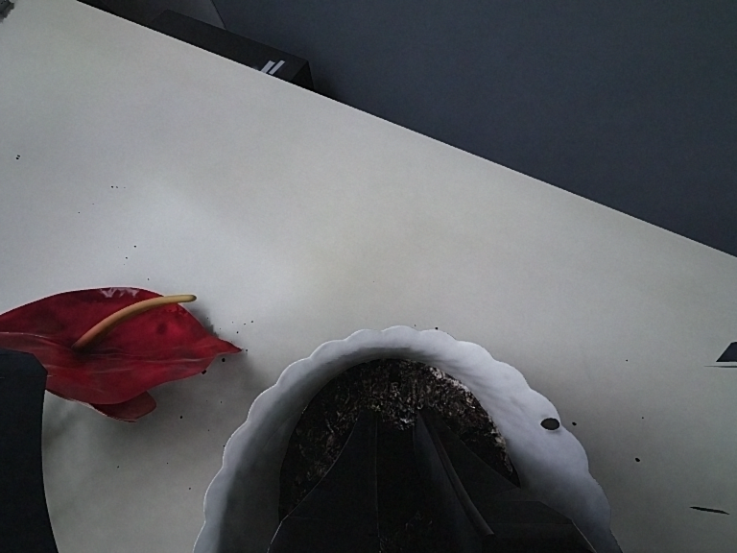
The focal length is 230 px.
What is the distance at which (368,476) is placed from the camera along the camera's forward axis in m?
0.068

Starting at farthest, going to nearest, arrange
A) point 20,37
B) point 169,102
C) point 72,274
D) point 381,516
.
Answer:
1. point 20,37
2. point 169,102
3. point 72,274
4. point 381,516

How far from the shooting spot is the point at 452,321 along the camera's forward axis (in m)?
0.171

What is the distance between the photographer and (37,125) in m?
0.227

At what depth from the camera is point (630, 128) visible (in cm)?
38.8

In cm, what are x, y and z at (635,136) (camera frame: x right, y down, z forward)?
(45.3, -23.7, 39.3)

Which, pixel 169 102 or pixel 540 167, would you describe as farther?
pixel 540 167

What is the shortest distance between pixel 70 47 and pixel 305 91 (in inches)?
10.91

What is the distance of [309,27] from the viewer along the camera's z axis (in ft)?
1.666

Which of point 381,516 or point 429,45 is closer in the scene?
point 381,516

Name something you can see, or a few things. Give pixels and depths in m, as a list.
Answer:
- white pot [252,446]: 0.078 m
- artificial anthurium plant [149,343]: 0.139 m
- dark brown soil [471,400]: 0.104 m

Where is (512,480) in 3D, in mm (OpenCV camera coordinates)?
(59, 83, 94)

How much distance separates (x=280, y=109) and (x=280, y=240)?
5.66 inches

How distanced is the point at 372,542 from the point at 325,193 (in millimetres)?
205

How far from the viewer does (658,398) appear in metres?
0.156

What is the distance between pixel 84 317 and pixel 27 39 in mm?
392

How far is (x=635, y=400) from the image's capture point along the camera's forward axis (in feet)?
0.511

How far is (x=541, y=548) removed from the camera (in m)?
0.045
